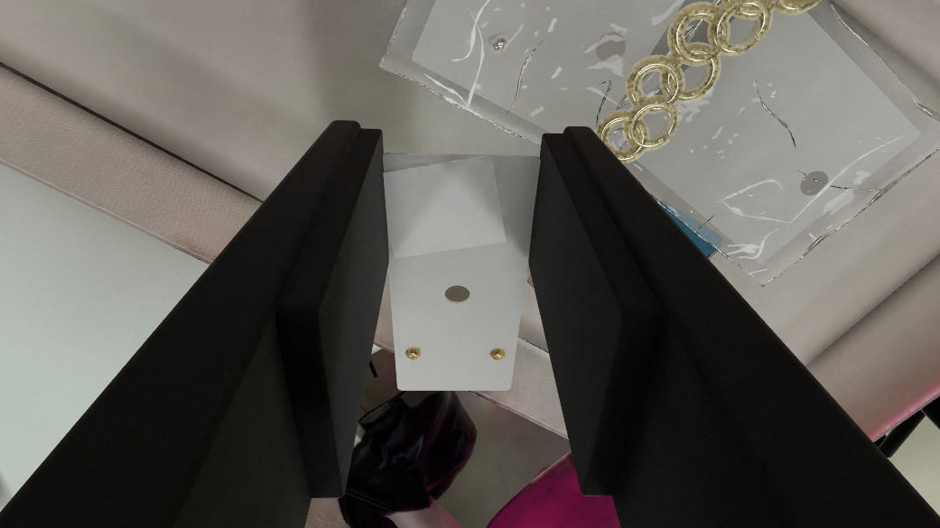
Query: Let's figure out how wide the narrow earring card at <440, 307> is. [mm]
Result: 23
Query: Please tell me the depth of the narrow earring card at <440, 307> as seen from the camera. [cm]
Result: 9.1
